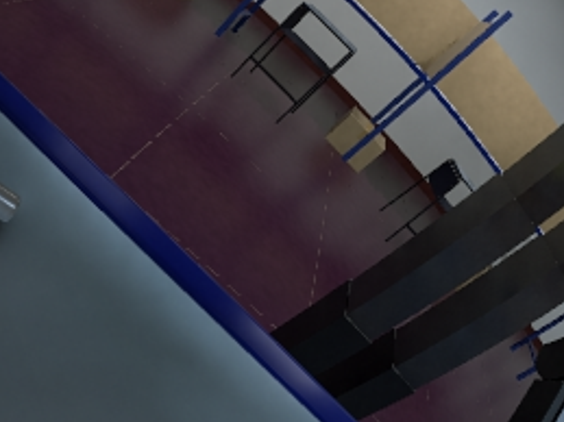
which one closer to camera, pixel x=377, y=351 or pixel x=312, y=275? Answer in a sentence. Answer: Pixel x=377, y=351 is closer to the camera.
which one closer to camera, pixel x=127, y=316 or pixel x=25, y=90? Answer in a sentence. Answer: Pixel x=127, y=316 is closer to the camera.
which one closer to camera, pixel x=83, y=140 or pixel x=166, y=159? Answer in a sentence. Answer: Pixel x=83, y=140 is closer to the camera.
